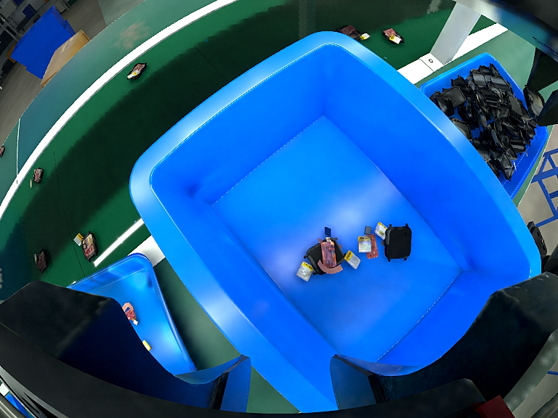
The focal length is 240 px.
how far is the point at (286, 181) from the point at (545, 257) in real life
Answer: About 434 millimeters
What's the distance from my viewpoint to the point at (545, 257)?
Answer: About 200 millimeters
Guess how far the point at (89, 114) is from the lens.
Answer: About 391 millimeters
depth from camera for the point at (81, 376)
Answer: About 12 millimeters
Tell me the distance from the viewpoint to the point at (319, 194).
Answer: About 311 millimeters
